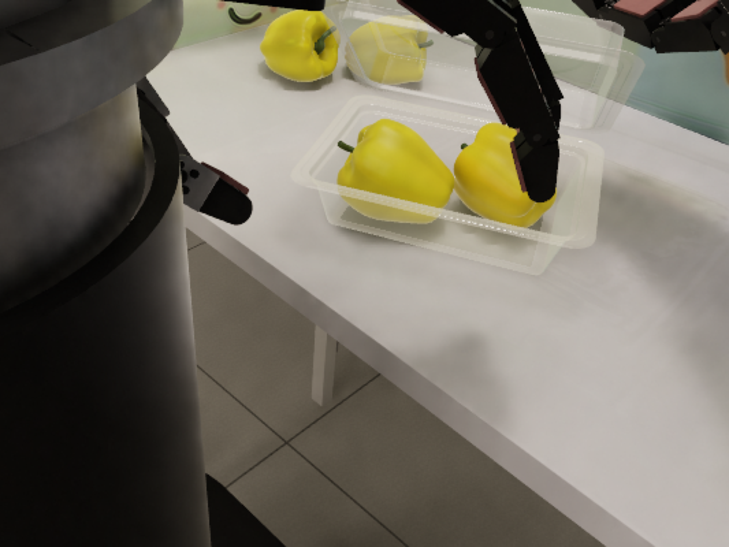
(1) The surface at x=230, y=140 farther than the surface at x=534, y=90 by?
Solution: It's 34.7cm deeper.
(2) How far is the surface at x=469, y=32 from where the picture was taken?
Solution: The camera is 32.4cm from the surface at x=469, y=32.
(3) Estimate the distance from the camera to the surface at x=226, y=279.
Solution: 169.1cm.
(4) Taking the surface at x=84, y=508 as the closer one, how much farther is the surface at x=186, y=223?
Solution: Something like 41.2cm.
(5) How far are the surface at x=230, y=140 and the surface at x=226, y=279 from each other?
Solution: Roughly 103.4cm.
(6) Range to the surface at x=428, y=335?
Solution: It's roughly 49.1cm from the lens.
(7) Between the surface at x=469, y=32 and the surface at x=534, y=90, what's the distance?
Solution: About 4.2cm apart.
